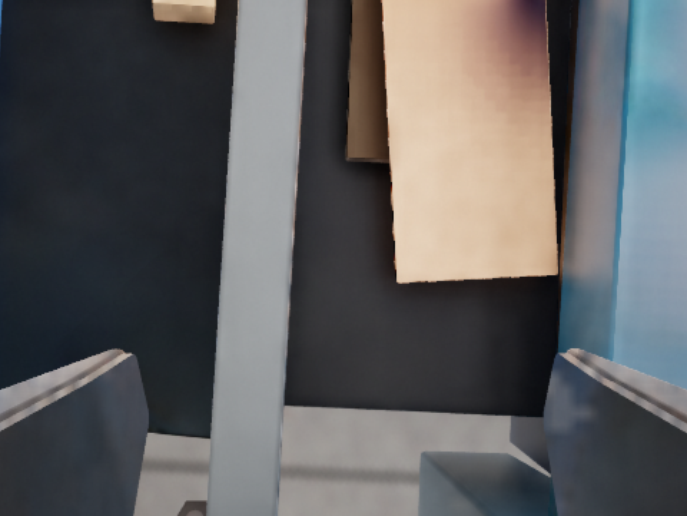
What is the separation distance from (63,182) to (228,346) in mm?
98

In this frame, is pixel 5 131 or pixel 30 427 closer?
pixel 30 427

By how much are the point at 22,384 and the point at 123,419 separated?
0.019m

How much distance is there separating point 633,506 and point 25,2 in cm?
38.6

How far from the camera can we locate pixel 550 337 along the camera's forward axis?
42.3cm

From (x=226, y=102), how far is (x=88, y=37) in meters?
0.060

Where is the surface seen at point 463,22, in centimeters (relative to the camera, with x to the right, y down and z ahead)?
(4.4, -8.8, 39.5)

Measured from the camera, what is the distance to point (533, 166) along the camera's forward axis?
0.395m

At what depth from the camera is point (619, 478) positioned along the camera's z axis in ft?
0.285

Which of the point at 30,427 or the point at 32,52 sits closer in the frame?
the point at 30,427

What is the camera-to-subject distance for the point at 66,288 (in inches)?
16.50

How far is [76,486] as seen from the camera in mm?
90

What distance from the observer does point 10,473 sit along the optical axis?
7.4 cm

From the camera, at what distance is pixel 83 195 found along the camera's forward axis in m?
0.419

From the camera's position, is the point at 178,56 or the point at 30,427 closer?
the point at 30,427

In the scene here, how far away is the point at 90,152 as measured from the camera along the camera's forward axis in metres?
0.419

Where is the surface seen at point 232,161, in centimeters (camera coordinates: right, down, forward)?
(-4.1, -3.5, 39.0)

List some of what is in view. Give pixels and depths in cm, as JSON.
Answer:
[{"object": "wide wooden board", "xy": [491, 50], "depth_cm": 39.5}]
